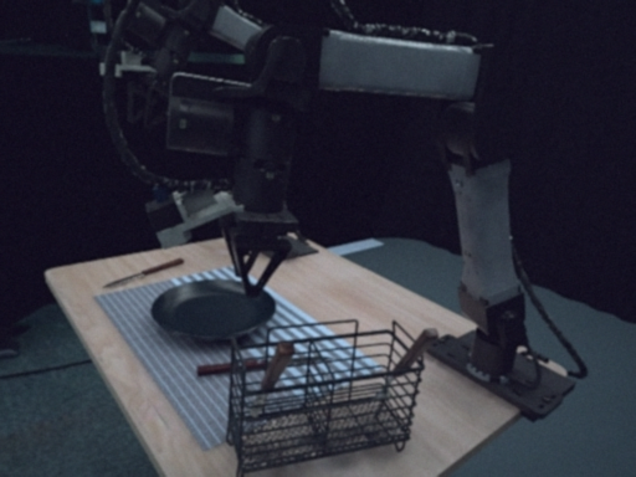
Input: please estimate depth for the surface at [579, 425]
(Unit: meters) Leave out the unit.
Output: 1.62
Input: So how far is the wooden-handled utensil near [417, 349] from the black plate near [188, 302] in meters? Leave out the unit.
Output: 0.50
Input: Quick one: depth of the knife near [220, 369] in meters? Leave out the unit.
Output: 0.66
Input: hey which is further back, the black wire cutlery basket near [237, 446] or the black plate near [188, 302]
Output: black plate
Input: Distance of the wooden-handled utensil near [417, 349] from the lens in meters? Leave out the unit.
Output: 0.47
